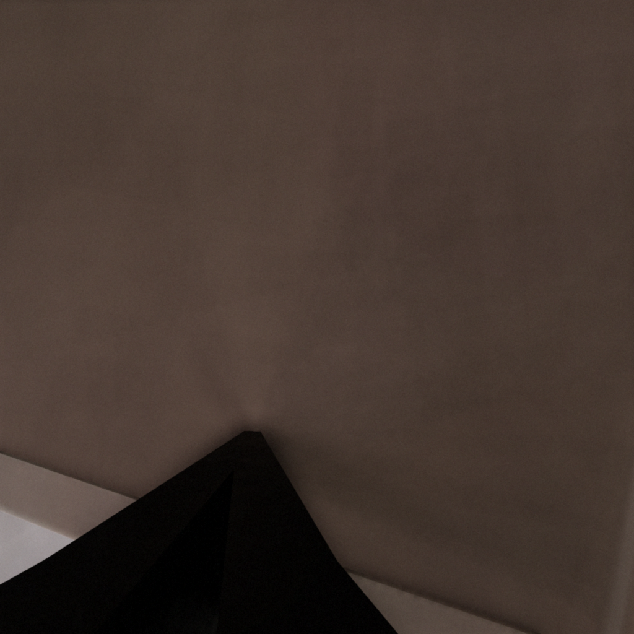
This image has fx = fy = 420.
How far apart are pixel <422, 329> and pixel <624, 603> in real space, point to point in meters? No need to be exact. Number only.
0.05

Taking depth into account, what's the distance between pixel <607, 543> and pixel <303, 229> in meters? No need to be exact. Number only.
0.07

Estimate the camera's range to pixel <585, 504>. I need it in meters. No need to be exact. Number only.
0.06

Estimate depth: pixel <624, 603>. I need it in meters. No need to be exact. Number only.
0.06

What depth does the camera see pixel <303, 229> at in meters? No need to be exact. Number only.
0.07

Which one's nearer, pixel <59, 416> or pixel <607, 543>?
pixel <607, 543>

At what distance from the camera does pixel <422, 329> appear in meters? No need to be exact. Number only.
0.07

